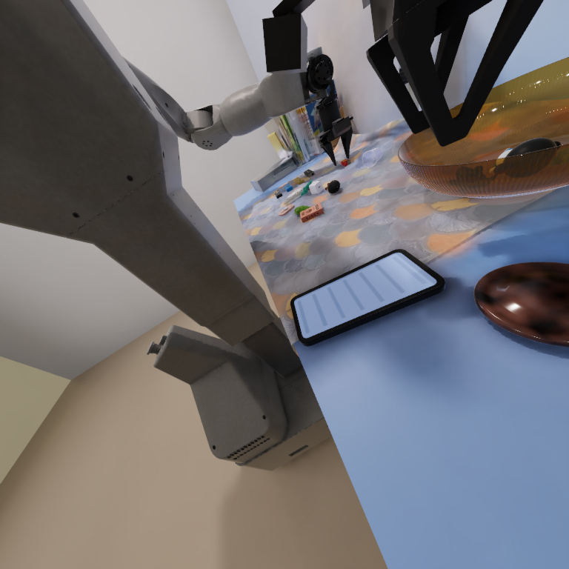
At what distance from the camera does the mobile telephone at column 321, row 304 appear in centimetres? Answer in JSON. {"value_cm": 24.2}
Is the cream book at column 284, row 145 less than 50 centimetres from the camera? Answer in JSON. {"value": false}
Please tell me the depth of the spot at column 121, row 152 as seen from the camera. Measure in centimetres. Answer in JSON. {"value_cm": 27.7}
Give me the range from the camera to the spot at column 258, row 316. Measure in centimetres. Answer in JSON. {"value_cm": 52.6}
